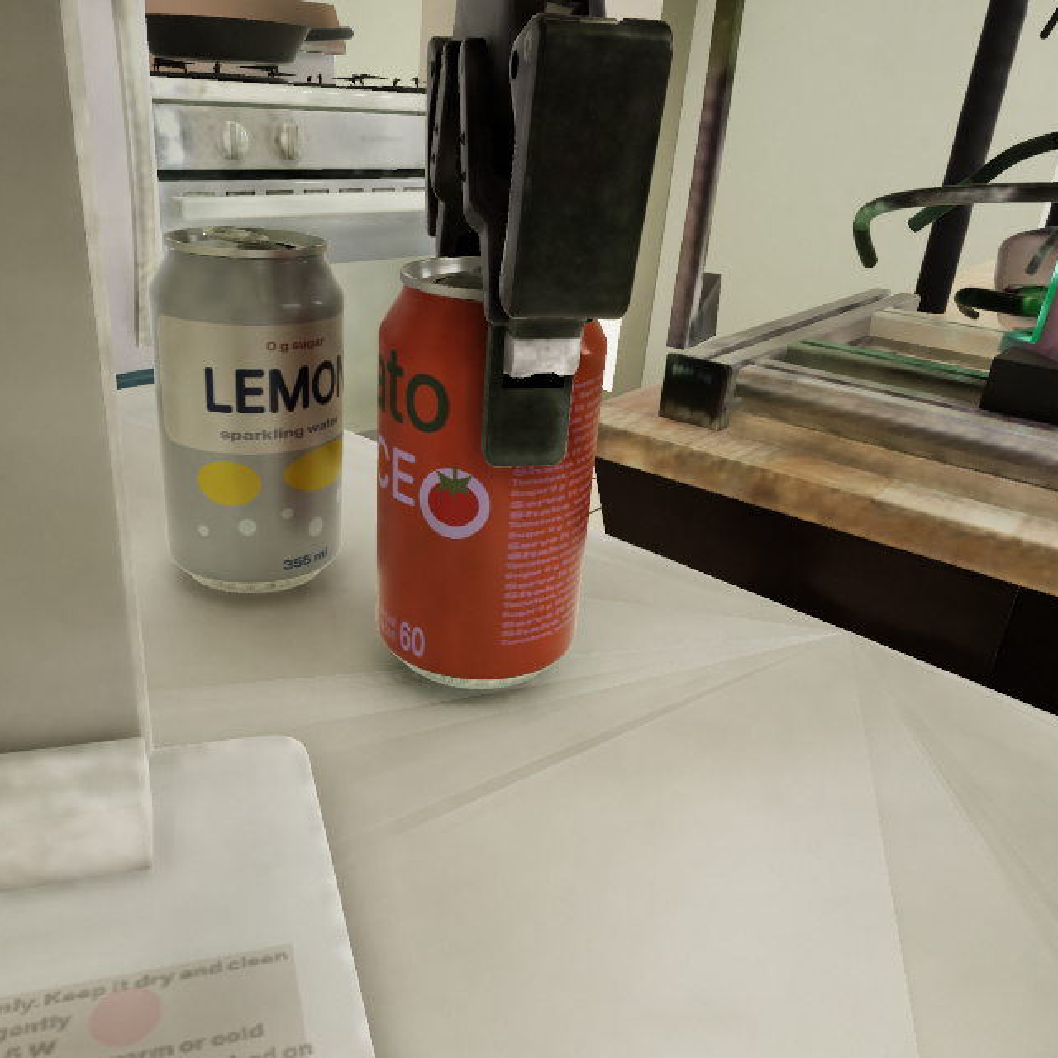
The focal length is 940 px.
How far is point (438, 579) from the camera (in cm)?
26.9
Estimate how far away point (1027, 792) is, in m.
0.267
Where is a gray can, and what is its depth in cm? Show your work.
Pixel: (230, 500)
Endpoints: (246, 228), (246, 593)
Span in pixels = 593 - 228 = 365 px
True span: about 12.6 cm
Distance from the camera = focal length * true span / span in pixels = 940 * 12.6 / 365 = 32.4 cm
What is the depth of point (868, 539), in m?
0.492
